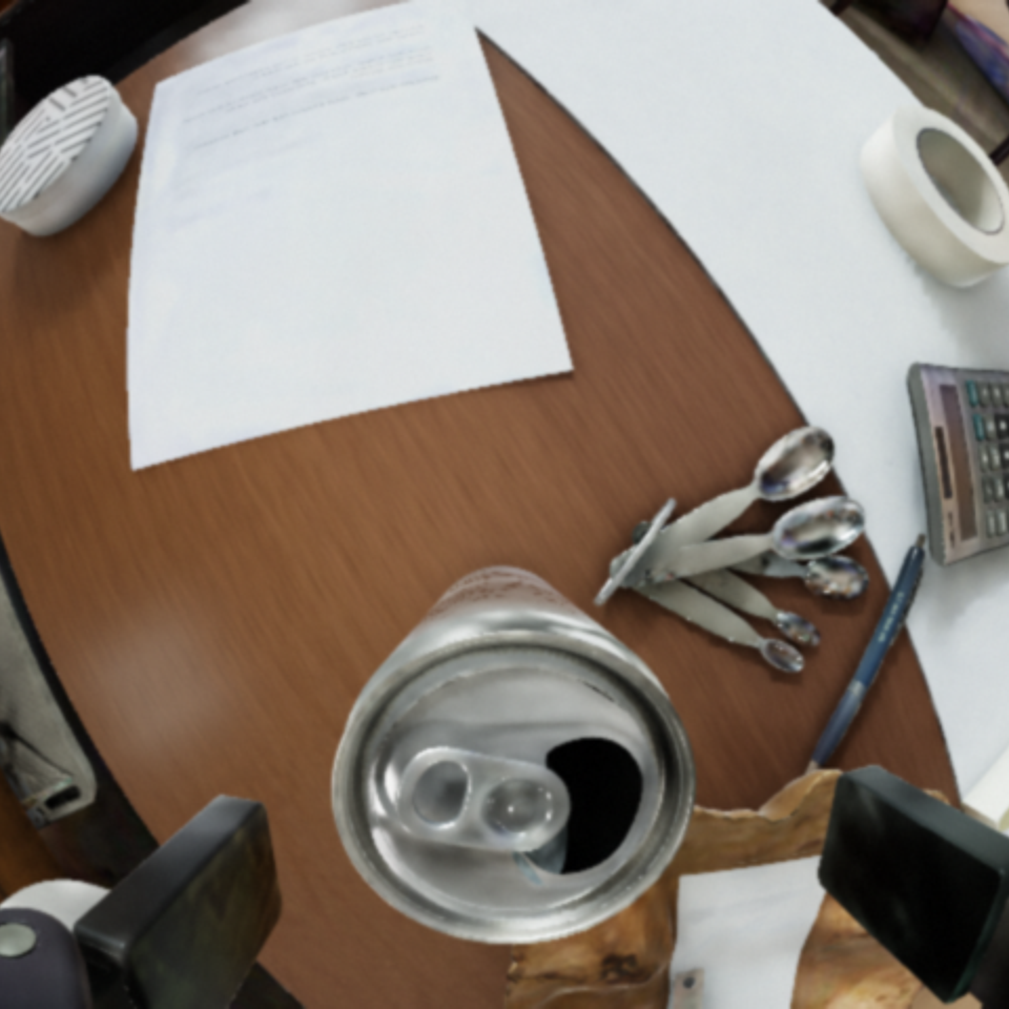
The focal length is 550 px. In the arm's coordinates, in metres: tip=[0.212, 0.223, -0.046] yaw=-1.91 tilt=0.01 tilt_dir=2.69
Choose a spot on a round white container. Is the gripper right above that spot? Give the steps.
Round white container: pixel (70, 204)
Spot straight below the gripper: (556, 814)
Error right in the image: about -0.265 m
Error up in the image: about 0.242 m
Image right, in the arm's axes = (cos(yaw), sin(yaw)) = (cos(-1.91), sin(-1.91)) = (-0.333, -0.943)
Image up, in the arm's axes = (-sin(yaw), cos(yaw)) = (0.943, -0.333)
Move = error right * image right + error up * image up = -0.265 * (-0.333, -0.943) + 0.242 * (0.943, -0.333) = (0.316, 0.169) m
Goal = tip + move = (0.212, 0.223) + (0.316, 0.169) = (0.528, 0.392) m
Length of the move = sqrt(0.316^2 + 0.169^2) = 0.358 m
Lined up (within 0.02 m)? 0.358 >= 0.02, so no
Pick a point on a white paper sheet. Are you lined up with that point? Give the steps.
White paper sheet: pixel (377, 251)
Spot straight below the gripper: (556, 814)
Error right in the image: about -0.065 m
Error up in the image: about 0.182 m
Image right, in the arm's axes = (cos(yaw), sin(yaw)) = (cos(-1.91), sin(-1.91)) = (-0.333, -0.943)
Image up, in the arm's axes = (-sin(yaw), cos(yaw)) = (0.943, -0.333)
Move = error right * image right + error up * image up = -0.065 * (-0.333, -0.943) + 0.182 * (0.943, -0.333) = (0.193, 0.001) m
Goal = tip + move = (0.212, 0.223) + (0.193, 0.001) = (0.405, 0.224) m
Length of the move = sqrt(0.193^2 + 0.001^2) = 0.193 m
Lined up (within 0.02 m)? 0.193 >= 0.02, so no
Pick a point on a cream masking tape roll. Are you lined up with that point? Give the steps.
Cream masking tape roll: pixel (951, 251)
Spot straight below the gripper: (556, 814)
Error right in the image: about 0.247 m
Error up in the image: about 0.203 m
Image right, in the arm's axes = (cos(yaw), sin(yaw)) = (cos(-1.91), sin(-1.91)) = (-0.333, -0.943)
Image up, in the arm's axes = (-sin(yaw), cos(yaw)) = (0.943, -0.333)
Move = error right * image right + error up * image up = 0.247 * (-0.333, -0.943) + 0.203 * (0.943, -0.333) = (0.109, -0.301) m
Goal = tip + move = (0.212, 0.223) + (0.109, -0.301) = (0.321, -0.078) m
Length of the move = sqrt(0.109^2 + (-0.301)^2) = 0.320 m
Lined up (within 0.02 m)? 0.320 >= 0.02, so no
